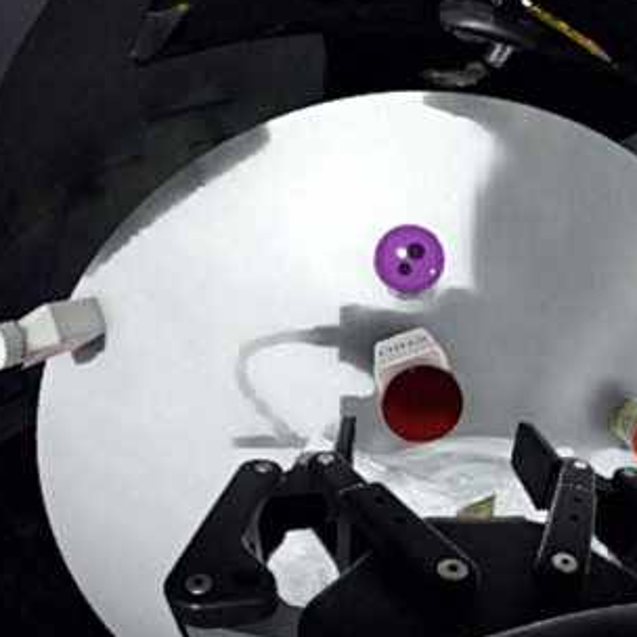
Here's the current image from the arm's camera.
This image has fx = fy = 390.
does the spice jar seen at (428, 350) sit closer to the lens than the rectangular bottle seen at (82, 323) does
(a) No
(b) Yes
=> (b) Yes
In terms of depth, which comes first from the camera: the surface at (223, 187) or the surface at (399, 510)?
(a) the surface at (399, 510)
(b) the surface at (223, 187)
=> (a) the surface at (399, 510)
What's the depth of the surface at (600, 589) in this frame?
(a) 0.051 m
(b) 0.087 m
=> (a) 0.051 m
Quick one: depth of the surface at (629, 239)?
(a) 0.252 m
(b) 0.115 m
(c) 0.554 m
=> (a) 0.252 m
